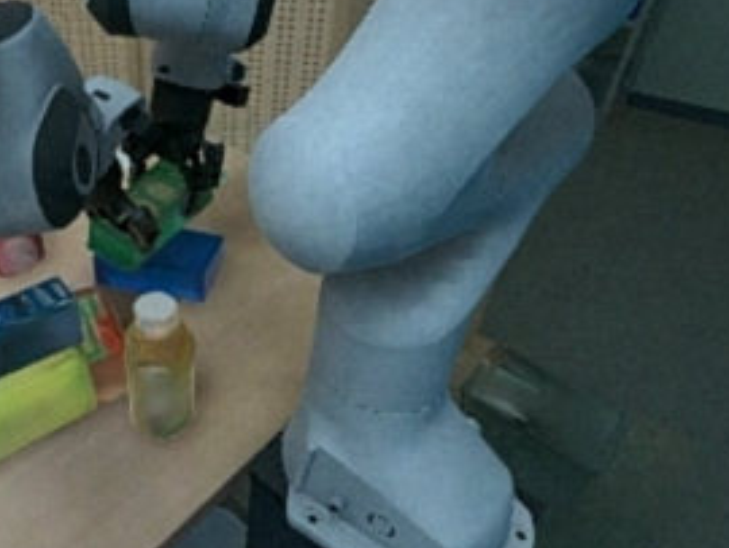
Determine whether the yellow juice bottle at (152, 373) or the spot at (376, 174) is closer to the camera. spot at (376, 174)
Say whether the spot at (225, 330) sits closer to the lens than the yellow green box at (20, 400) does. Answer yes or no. no
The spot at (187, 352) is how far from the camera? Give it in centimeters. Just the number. 53.7
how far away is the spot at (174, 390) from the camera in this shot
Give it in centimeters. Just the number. 54.2
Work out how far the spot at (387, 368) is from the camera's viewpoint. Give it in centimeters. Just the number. 44.9
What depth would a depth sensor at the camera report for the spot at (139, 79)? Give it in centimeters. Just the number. 125.8
